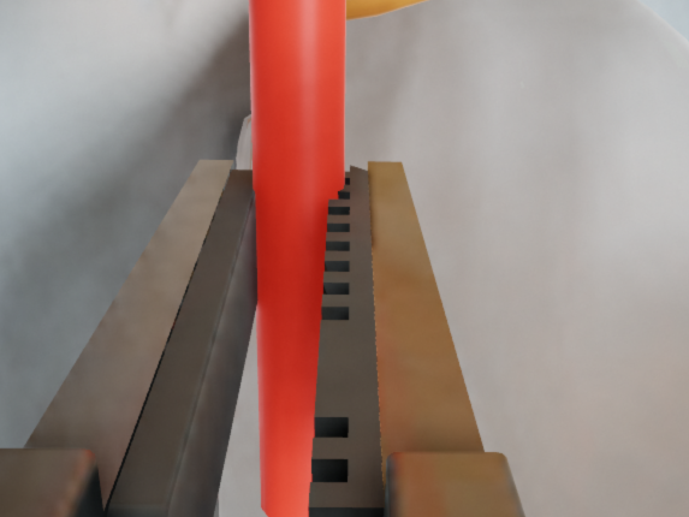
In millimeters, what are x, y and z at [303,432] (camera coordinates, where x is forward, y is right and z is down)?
(94, -4, 18)

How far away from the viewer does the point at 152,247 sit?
0.076 m

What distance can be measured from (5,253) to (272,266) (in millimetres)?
325

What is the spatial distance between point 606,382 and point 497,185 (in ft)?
0.211

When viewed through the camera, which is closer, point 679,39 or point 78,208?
point 679,39

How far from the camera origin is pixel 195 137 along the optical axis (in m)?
0.385

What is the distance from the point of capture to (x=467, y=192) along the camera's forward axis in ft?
0.682

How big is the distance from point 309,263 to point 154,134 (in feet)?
1.007

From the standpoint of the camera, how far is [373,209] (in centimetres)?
8.3

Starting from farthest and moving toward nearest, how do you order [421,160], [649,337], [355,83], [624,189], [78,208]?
1. [78,208]
2. [355,83]
3. [421,160]
4. [624,189]
5. [649,337]

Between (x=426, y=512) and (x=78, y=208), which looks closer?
(x=426, y=512)

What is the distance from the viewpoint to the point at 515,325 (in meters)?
0.173

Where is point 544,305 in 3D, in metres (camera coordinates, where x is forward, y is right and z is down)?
(0.173, 0.038, 0.009)

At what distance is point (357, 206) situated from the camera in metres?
0.085

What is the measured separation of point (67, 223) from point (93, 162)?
0.092ft

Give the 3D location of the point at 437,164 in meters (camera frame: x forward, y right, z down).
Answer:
(0.221, 0.022, -0.023)

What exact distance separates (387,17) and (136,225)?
0.159m

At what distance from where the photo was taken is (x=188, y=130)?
38.3 centimetres

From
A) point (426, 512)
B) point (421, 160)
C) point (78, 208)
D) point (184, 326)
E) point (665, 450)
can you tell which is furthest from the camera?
point (78, 208)

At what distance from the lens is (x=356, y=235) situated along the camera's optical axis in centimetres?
7.9

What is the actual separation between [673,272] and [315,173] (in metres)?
0.106

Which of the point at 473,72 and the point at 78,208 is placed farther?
the point at 78,208

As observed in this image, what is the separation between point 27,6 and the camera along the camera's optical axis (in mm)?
356
